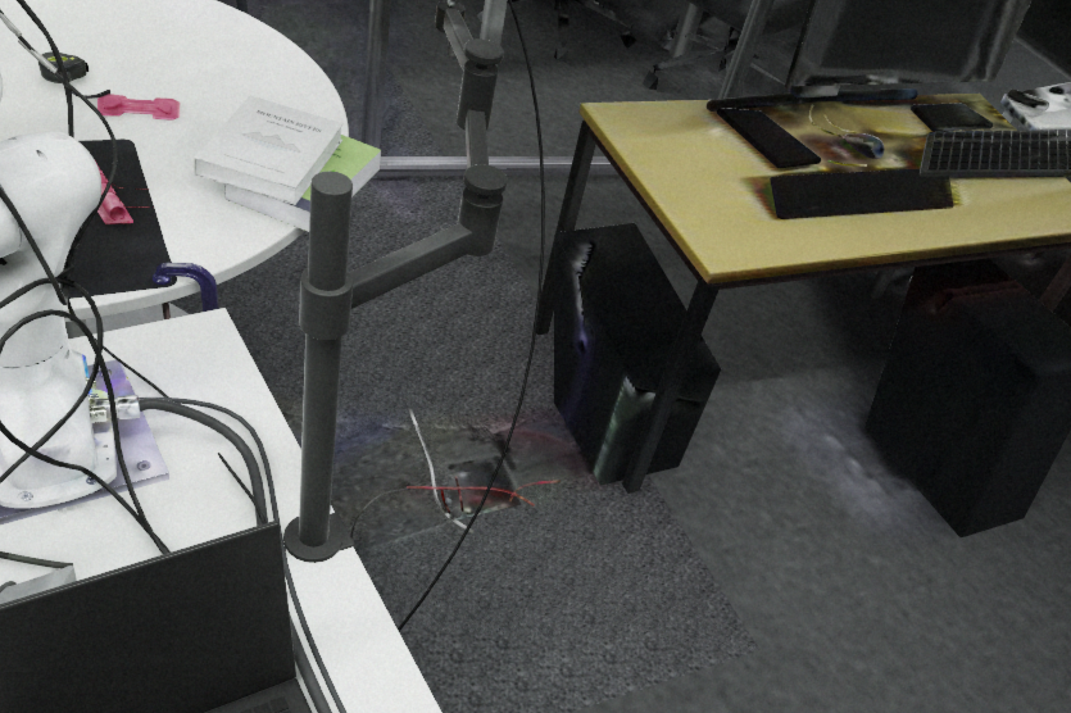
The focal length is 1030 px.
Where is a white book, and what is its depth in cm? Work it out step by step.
Position in the image: (282, 164)
Opposite edges: (216, 133), (324, 165)
Size in the image = sqrt((324 - 216)^2 + (165 - 133)^2) = 113 px
Physical size ≈ 19.3 cm
Distance from the camera = focal length * physical size / size in the image = 1030 * 19.3 / 113 = 175.9 cm
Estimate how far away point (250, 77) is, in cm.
211.8
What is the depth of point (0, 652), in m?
0.948
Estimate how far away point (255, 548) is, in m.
1.045
